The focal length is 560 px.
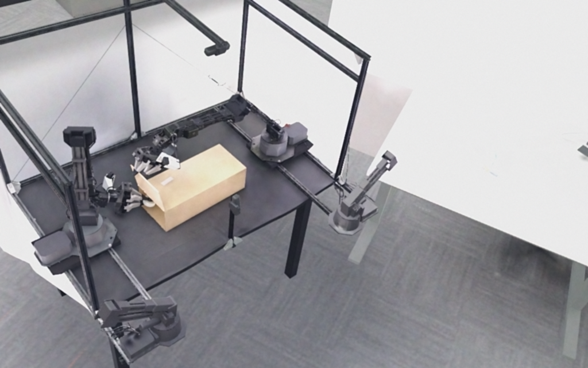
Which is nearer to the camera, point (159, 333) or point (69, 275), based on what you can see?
point (159, 333)

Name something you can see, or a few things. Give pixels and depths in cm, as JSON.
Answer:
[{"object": "light tan box", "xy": [205, 175], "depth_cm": 235.0}]

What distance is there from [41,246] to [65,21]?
0.82 meters

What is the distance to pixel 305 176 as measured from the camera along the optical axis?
102.27 inches

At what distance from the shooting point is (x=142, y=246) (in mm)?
2205

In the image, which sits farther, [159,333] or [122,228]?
[122,228]

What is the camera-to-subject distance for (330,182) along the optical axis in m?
2.59

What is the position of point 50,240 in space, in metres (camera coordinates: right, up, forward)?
(-0.894, -0.206, 2.069)

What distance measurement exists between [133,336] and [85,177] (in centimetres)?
58.4

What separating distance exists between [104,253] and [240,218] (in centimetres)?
56.0

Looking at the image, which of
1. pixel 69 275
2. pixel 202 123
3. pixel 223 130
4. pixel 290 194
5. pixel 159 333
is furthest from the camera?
pixel 223 130

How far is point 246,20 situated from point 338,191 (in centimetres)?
90.1

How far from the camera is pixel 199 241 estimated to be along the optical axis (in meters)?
2.26

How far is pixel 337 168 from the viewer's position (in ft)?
8.31

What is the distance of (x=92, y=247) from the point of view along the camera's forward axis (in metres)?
2.12

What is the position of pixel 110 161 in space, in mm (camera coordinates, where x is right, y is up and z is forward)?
(-817, 98, 2508)

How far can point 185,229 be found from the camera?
229.2 centimetres

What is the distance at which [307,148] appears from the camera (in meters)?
2.69
